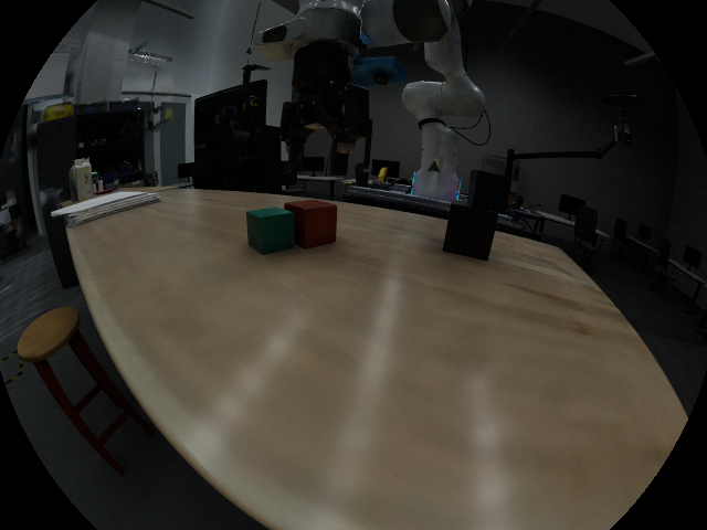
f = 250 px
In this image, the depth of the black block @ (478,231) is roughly 12.0 inches.
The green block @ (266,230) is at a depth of 10.7 inches.
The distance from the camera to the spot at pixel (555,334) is 6.4 inches.
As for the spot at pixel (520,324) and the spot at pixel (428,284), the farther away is the spot at pixel (428,284).
